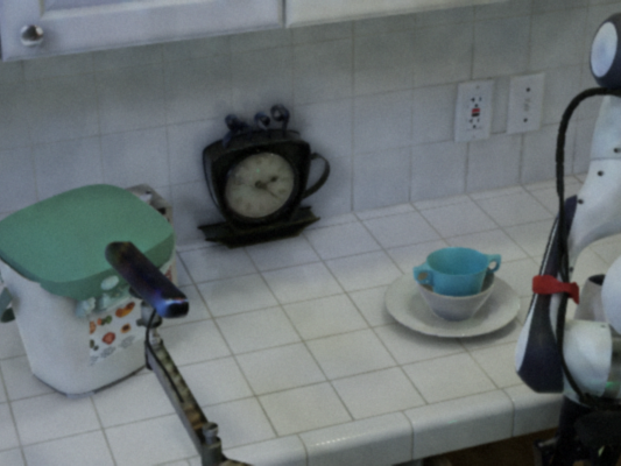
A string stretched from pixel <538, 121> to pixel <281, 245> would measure 1.8ft.
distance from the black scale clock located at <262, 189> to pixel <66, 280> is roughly 1.8ft
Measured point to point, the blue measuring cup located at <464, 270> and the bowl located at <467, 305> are 0.3ft apart.
